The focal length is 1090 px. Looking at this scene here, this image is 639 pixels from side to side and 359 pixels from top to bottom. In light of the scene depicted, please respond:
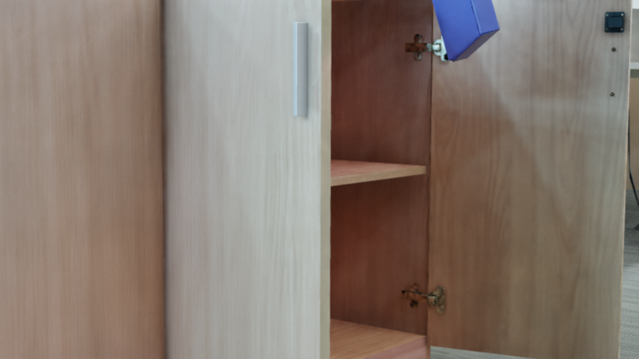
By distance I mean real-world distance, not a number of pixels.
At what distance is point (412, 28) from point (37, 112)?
3.762 feet

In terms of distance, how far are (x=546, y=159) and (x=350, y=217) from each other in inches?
20.88

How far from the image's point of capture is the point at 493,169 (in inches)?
97.58

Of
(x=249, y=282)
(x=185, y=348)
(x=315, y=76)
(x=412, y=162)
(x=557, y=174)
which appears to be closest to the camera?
(x=315, y=76)

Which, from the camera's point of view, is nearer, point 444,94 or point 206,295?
point 206,295

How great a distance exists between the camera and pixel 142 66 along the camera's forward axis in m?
1.795

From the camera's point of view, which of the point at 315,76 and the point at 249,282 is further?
the point at 249,282

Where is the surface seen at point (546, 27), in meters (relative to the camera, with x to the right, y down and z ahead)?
(0.500, -0.336, 2.398)

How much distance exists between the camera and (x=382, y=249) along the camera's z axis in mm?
2652

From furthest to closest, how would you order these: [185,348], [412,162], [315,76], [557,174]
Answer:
[412,162], [557,174], [185,348], [315,76]

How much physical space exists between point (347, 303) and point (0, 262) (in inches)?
49.87

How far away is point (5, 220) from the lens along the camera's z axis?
5.260 feet

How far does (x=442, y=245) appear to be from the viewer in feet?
8.356

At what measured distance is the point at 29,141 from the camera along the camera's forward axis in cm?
162.6

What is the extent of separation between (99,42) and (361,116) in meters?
1.045

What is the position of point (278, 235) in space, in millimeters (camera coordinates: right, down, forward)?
(-60, 82, 1602)

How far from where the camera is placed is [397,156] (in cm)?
260.4

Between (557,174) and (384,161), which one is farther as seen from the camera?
(384,161)

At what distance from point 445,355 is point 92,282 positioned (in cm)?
120.5

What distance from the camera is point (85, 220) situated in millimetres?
1721

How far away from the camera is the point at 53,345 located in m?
1.688

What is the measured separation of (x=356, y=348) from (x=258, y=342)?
2.761ft

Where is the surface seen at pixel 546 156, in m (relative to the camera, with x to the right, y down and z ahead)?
(0.505, -0.052, 2.423)
